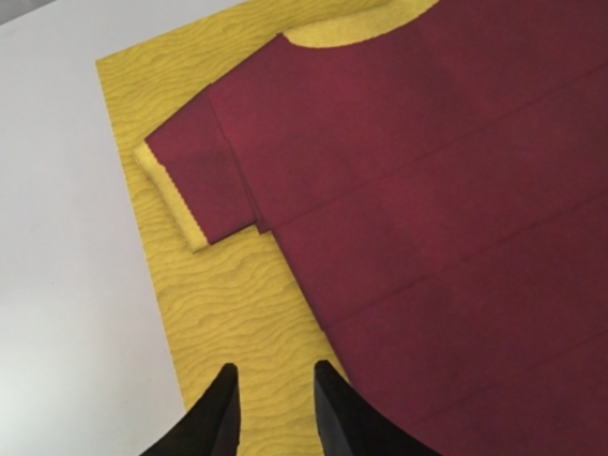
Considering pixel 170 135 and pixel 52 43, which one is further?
pixel 52 43

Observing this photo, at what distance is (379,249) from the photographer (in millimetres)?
203

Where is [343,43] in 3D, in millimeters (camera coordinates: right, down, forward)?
(27, -138, 238)

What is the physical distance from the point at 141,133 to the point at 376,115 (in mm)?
179

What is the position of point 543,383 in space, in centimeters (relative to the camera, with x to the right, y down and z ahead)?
(13.9, 9.3, 18.5)

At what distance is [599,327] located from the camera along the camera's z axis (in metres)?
0.192

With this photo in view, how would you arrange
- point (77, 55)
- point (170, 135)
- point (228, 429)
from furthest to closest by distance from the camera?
point (77, 55)
point (170, 135)
point (228, 429)

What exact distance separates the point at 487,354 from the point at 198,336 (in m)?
0.184

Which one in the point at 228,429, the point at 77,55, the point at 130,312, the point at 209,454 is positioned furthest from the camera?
the point at 77,55

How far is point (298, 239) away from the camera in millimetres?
204

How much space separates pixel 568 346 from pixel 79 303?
39.8cm

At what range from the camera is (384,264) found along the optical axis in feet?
0.657

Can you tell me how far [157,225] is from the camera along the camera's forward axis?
0.211 meters

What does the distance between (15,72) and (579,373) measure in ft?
1.972

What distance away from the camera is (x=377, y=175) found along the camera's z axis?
0.215 m

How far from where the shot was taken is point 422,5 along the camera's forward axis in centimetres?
24.5

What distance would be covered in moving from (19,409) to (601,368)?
469 millimetres

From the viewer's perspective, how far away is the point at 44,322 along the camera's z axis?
27.2cm

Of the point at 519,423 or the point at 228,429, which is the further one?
the point at 519,423

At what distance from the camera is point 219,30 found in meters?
0.248

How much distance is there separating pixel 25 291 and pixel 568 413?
0.460m

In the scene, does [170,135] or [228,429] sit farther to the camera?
[170,135]

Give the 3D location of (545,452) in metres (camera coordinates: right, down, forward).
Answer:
(0.136, 0.130, 0.176)
